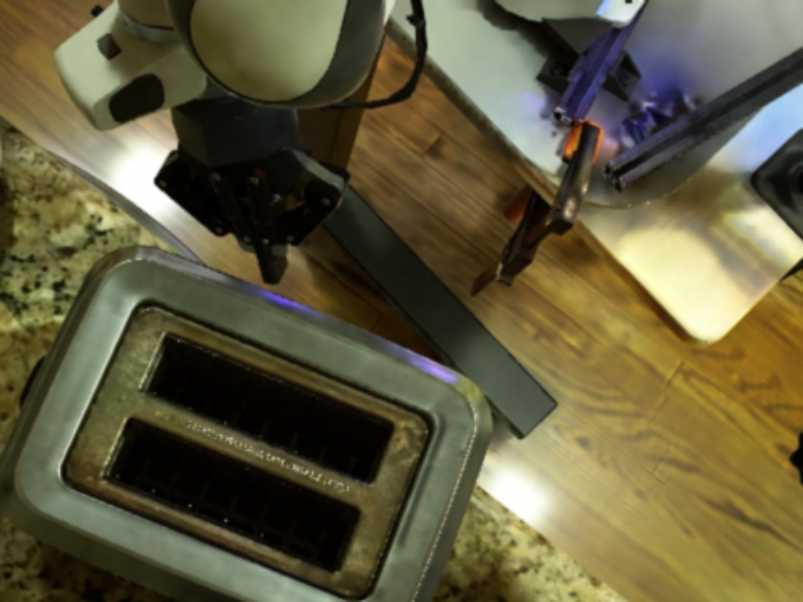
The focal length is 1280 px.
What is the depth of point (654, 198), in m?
1.05
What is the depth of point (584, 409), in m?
1.92
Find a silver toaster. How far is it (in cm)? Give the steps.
Pixel: (227, 451)
Opposite edges: (32, 369), (455, 538)
Size in the image = √((455 − 32)² + (538 − 369)²) = 456 px
Actual size ≈ 26.2 cm
Depth = focal length × actual size ÷ size in the image = 1280 × 26.2 ÷ 456 = 73.5 cm
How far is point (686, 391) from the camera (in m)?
1.95
